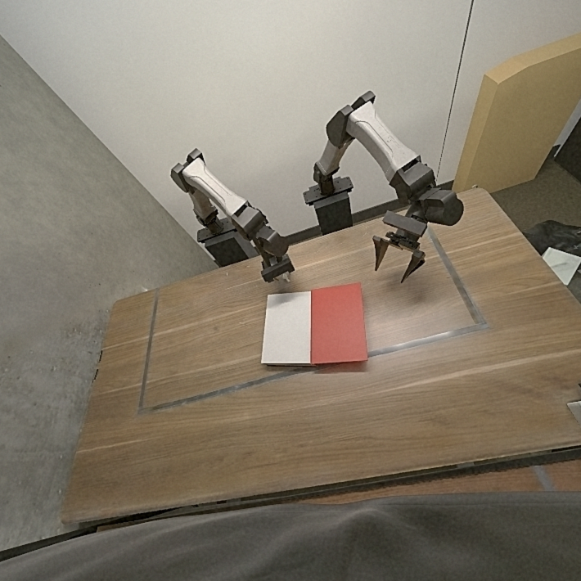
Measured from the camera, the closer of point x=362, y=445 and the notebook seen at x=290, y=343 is point x=362, y=445.
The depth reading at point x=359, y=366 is 27.9 in.
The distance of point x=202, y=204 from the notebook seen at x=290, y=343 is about 22.7 in.
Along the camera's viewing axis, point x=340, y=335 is 28.3 in out.
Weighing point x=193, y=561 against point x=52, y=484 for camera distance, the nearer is point x=193, y=561.
